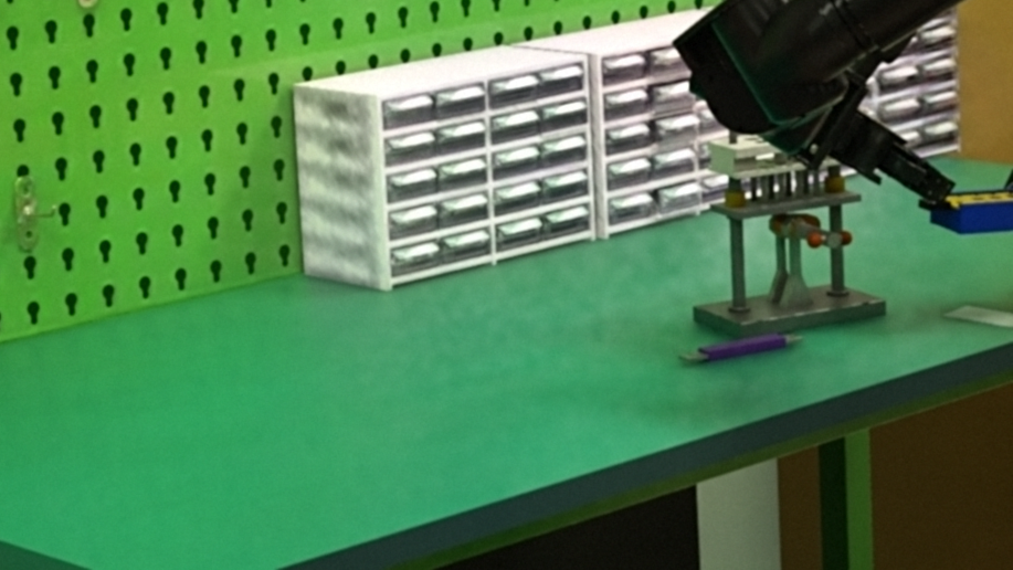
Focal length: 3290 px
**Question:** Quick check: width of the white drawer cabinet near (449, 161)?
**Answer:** 0.36 m.

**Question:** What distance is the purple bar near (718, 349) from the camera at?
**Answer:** 3.29 m.

